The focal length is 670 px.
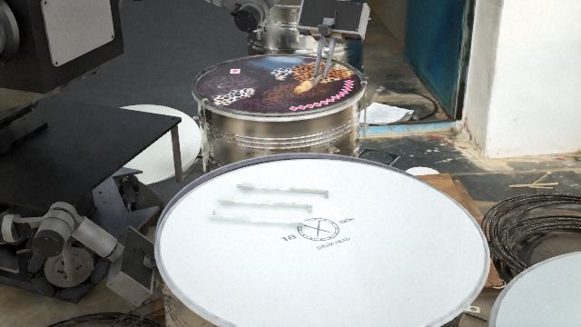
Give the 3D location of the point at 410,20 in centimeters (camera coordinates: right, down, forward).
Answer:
(53.4, -63.5, 297.1)

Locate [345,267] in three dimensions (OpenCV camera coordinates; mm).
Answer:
(74, 140, 902)

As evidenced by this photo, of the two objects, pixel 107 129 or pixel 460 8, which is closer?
pixel 107 129

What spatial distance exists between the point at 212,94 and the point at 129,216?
38.2 cm

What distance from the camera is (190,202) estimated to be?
1.050m

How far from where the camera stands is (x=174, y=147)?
1.765 meters

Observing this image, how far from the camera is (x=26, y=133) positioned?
163.3 cm

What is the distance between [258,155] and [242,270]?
24.51 inches

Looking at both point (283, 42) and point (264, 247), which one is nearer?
point (264, 247)

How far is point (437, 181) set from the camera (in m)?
2.056

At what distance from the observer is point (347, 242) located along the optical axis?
0.954 metres

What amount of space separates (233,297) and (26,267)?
1048mm

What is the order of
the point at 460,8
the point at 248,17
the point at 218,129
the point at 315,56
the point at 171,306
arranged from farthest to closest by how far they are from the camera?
the point at 460,8, the point at 315,56, the point at 248,17, the point at 218,129, the point at 171,306

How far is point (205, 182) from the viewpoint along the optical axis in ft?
3.642

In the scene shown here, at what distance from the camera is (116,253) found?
130.3cm

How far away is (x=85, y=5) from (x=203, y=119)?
0.350 metres

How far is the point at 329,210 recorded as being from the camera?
3.390 ft
